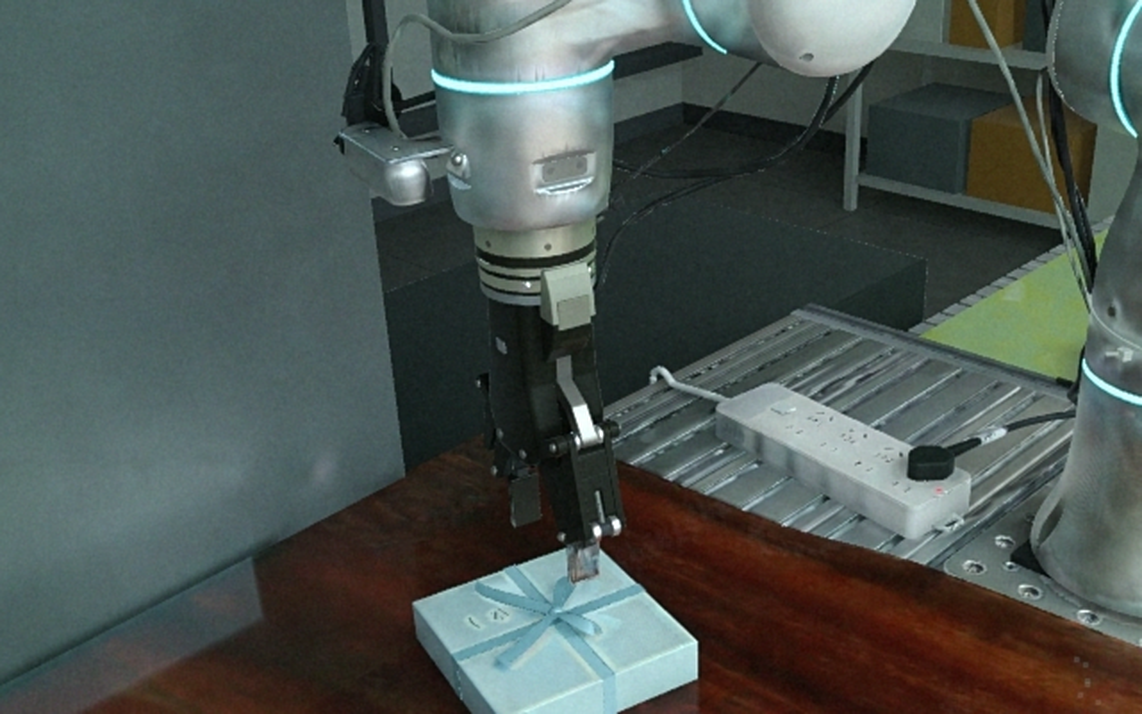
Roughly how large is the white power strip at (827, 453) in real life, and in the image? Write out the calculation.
True size ≈ 24.2 cm
Endpoints: (719, 403), (959, 515)
Size in the image = √((959 − 719)² + (515 − 403)²) = 265 px
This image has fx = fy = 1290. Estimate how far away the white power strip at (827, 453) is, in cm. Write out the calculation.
Depth = focal length × true size / size in the image = 1290 × 24.2 / 265 = 117.8 cm
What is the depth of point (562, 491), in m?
0.78
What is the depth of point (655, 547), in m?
1.04
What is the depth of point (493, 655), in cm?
87.1
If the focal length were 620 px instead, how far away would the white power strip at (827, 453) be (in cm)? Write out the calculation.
Depth = focal length × true size / size in the image = 620 × 24.2 / 265 = 56.6 cm
